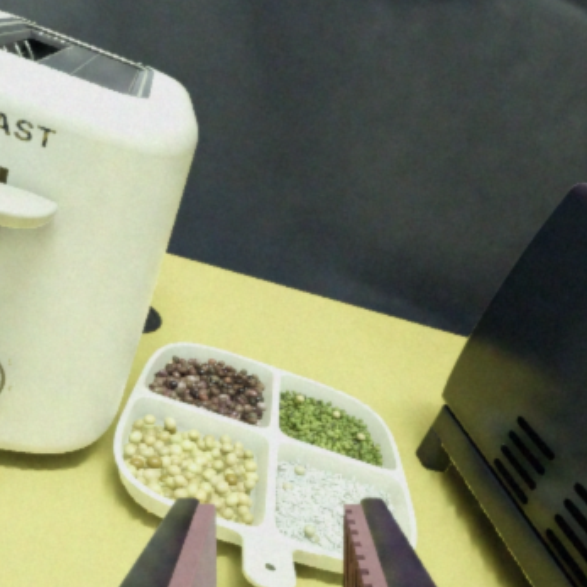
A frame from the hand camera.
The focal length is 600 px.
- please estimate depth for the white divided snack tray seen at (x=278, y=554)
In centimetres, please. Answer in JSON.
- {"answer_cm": 24.9}
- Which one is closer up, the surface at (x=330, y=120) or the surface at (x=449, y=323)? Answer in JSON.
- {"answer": "surface at (x=330, y=120)"}
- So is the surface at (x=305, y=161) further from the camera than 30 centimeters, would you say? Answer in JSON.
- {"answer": true}
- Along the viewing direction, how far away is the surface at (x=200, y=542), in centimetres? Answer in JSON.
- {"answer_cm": 8.8}
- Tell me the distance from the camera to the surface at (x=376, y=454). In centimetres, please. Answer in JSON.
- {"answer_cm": 37.8}
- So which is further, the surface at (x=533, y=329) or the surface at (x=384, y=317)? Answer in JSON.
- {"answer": "surface at (x=384, y=317)"}
